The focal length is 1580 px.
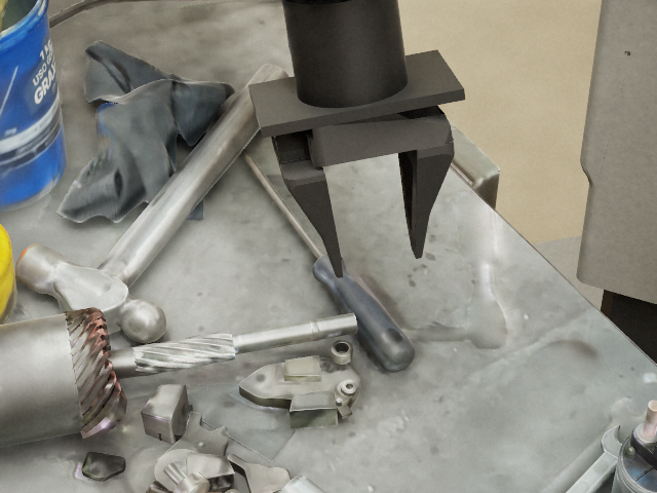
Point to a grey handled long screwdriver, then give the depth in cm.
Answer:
[348,290], 99.4 cm

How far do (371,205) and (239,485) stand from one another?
9.33 inches

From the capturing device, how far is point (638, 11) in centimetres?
105.8

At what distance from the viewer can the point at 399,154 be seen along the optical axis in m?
0.85

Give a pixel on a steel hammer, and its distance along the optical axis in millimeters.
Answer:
(223,148), 1076 millimeters

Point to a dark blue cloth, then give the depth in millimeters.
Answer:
[105,191], 1040 millimeters

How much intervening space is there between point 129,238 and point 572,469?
31.7cm

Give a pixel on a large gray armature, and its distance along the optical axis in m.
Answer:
(50, 385), 0.900 m

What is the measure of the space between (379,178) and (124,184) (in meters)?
0.17

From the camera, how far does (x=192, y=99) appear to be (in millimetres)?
1084

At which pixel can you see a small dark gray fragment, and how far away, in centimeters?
(110, 468), 92.6 centimeters

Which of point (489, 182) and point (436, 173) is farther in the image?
point (489, 182)

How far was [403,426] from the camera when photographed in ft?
3.11

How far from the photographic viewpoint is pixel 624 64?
1095 millimetres

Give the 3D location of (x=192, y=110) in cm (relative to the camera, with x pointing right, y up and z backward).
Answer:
(-9.3, 9.3, -108.5)

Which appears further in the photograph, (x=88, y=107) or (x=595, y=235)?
(x=595, y=235)

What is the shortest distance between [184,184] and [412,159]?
0.922 feet

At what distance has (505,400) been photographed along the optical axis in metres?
0.96

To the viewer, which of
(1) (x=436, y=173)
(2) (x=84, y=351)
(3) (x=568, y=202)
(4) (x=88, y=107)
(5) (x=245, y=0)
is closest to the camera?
(1) (x=436, y=173)

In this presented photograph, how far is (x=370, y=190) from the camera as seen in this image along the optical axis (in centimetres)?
108.1

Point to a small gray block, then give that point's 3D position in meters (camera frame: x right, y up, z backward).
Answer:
(171, 399), at (-0.093, -0.090, -0.935)

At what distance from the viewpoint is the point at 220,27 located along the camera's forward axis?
3.932 feet

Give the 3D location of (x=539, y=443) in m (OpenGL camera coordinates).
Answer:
(0.125, -0.117, -0.939)
